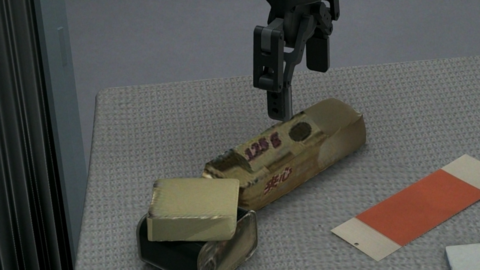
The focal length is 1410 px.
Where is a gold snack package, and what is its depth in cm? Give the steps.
Pixel: (300, 143)
Opposite edges: (270, 127), (302, 183)
Apparent size = √((302 − 270)² + (183 − 127)²) = 64 px
Actual size ≈ 7.2 cm
Distance from the camera = focal length × actual size / apparent size = 1410 × 7.2 / 64 = 158.6 cm
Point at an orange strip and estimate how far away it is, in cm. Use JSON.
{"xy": [454, 192], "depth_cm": 150.0}
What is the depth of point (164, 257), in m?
1.39
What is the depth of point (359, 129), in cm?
156.7
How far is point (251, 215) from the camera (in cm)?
140.4
